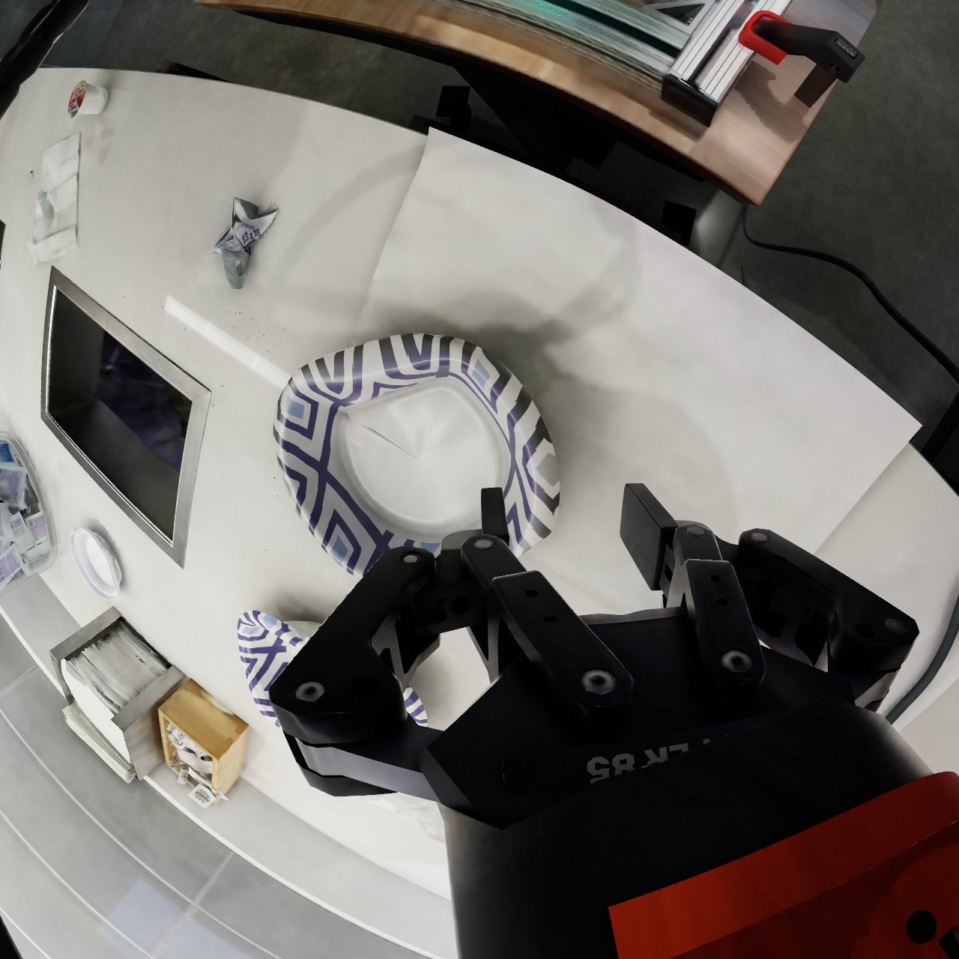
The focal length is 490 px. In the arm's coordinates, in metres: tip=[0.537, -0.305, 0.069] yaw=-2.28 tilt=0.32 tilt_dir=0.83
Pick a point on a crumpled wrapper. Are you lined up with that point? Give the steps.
Crumpled wrapper: pixel (232, 243)
Spot straight below the gripper: (582, 448)
Gap right in the picture ~ -0.204 m
Gap up in the picture ~ 0.123 m
Picture right, in the arm's axes = (cos(yaw), sin(yaw)) = (cos(-2.28), sin(-2.28)) = (-0.651, -0.759)
Picture up, in the arm's axes = (-sin(yaw), cos(yaw)) = (0.759, -0.651)
Move = gap right * picture right + gap up * picture up = -0.204 * (-0.651, -0.759) + 0.123 * (0.759, -0.651) = (0.226, 0.075) m
Goal = tip + move = (0.537, -0.305) + (0.226, 0.075) = (0.763, -0.230) m
Distance to move = sqrt(0.226**2 + 0.075**2) = 0.238 m
Lined up (within 0.02 m)? 0.238 >= 0.02, so no
